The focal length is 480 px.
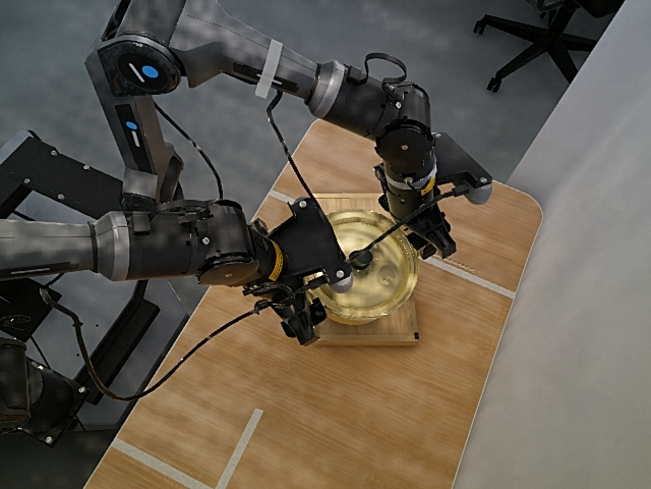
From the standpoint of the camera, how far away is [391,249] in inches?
26.46

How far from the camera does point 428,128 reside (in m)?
0.484

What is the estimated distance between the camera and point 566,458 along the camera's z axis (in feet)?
1.260

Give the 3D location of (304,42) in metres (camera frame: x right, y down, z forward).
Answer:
(-0.090, -0.874, 2.095)

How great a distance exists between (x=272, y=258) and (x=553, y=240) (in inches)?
17.63

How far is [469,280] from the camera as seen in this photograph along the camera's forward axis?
78.4 cm

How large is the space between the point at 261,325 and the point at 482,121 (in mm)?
1527

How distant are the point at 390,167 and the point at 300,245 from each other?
130 mm

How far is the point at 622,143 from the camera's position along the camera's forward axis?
0.610 meters

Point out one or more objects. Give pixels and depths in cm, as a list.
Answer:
- chair (558,47): 196.6 cm

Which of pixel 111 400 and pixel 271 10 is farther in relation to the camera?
pixel 271 10

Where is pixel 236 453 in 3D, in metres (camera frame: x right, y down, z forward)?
(-0.119, 0.280, 0.648)

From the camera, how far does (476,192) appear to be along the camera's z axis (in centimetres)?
56.9

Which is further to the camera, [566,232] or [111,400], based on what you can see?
[111,400]

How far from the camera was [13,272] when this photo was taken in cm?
34.4

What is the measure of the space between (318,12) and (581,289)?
2025 millimetres

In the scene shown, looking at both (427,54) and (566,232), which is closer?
(566,232)

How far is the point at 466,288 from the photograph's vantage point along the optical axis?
2.550 ft
